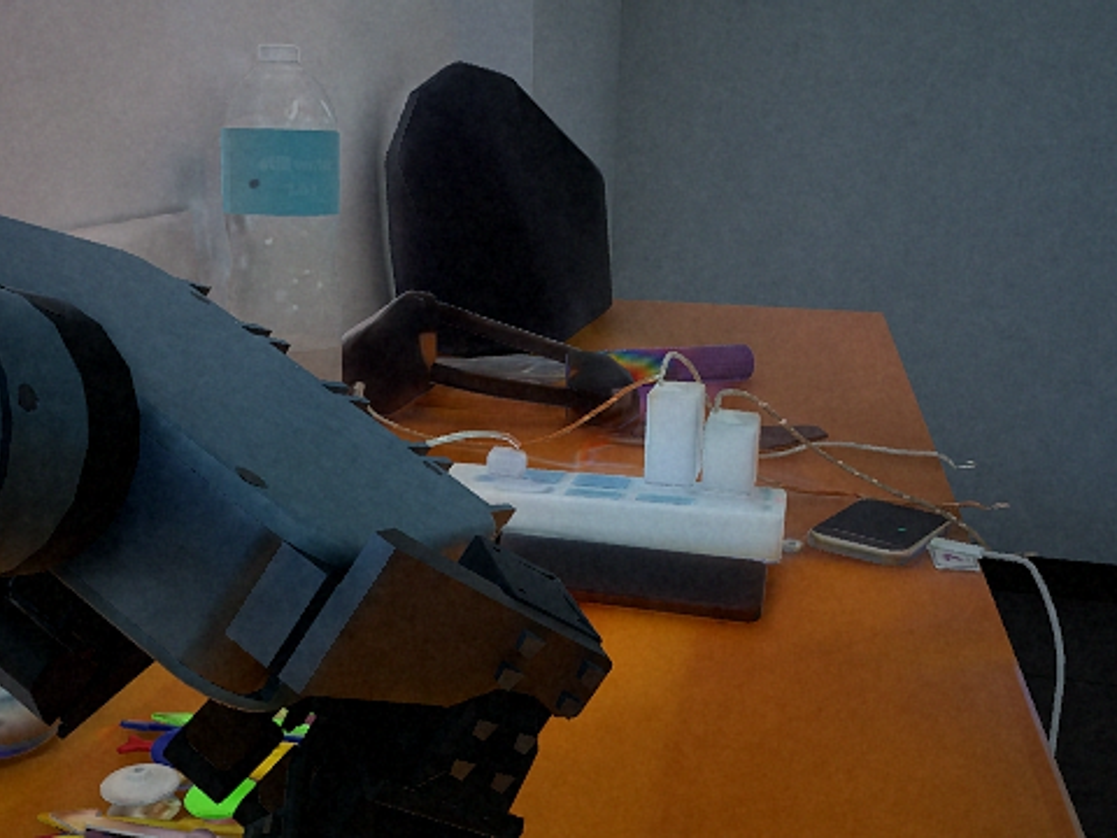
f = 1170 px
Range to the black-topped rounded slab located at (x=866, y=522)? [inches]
27.9

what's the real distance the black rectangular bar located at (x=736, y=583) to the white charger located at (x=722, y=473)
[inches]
3.7

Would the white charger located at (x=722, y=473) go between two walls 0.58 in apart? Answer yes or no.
no

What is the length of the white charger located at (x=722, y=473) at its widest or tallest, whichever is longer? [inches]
2.0

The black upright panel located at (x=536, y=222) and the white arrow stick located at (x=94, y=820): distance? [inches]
45.4

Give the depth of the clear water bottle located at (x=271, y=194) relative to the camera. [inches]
35.5

